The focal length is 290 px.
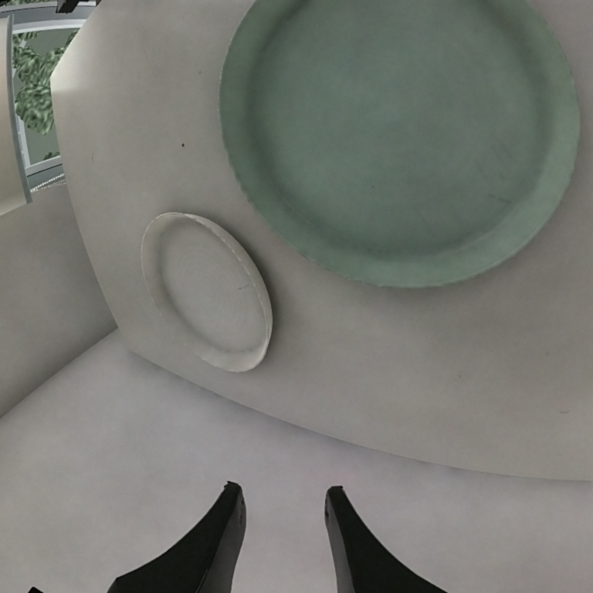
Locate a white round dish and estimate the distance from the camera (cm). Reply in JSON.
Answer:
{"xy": [222, 293], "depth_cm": 28.5}

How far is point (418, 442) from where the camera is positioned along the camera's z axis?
25.9cm

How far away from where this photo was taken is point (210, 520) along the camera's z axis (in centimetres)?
7.1

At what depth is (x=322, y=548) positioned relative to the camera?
0.205m

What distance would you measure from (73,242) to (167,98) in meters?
0.520

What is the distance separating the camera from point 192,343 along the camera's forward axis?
0.347 metres

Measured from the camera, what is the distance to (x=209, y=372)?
39.7cm

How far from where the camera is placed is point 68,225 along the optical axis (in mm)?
512

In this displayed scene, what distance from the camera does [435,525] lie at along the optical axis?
20.0 centimetres

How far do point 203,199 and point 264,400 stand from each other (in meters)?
0.253

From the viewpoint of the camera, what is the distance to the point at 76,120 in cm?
29.2

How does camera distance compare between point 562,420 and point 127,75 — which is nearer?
point 562,420

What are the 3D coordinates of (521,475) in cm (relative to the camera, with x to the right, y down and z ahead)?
(24.8, 19.7, 20.8)

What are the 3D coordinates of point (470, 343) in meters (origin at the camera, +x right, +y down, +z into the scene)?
(0.127, 0.034, 0.183)

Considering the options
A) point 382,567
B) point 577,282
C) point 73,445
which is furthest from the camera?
point 73,445

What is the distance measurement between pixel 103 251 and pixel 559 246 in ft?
1.848

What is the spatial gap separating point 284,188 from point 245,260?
79 millimetres

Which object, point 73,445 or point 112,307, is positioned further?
point 112,307

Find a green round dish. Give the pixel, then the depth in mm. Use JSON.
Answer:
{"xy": [462, 157], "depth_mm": 113}
